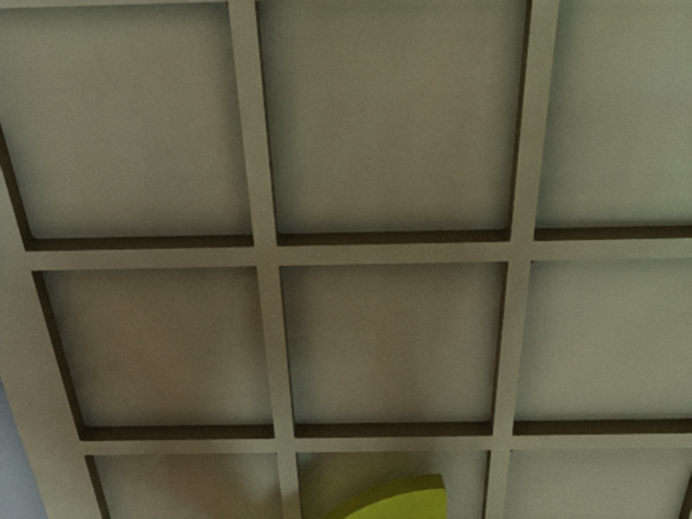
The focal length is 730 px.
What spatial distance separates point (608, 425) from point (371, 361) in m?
0.034

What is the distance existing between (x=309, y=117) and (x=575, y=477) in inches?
2.57

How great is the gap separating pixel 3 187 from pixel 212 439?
42mm

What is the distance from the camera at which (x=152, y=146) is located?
0.081 meters

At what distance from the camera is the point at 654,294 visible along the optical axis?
0.089 metres

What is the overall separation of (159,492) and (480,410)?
0.160 ft

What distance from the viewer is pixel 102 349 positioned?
9.5cm

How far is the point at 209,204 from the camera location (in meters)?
0.084

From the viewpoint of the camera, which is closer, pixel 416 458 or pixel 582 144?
pixel 582 144

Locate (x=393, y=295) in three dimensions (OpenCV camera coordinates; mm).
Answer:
(6, 4, 90)

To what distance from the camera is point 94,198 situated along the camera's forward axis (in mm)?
84

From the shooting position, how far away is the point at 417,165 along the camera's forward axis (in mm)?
81

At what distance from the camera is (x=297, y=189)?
3.27 inches

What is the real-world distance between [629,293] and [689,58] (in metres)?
0.029

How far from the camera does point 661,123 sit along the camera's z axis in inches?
3.09

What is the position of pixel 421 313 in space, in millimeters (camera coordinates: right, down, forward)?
(9, 7, 91)

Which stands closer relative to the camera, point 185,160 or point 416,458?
point 185,160

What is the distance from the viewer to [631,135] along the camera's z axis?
79 millimetres

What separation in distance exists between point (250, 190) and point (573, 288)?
0.134 ft

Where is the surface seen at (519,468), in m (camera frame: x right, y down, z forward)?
(0.025, 0.030, 0.104)
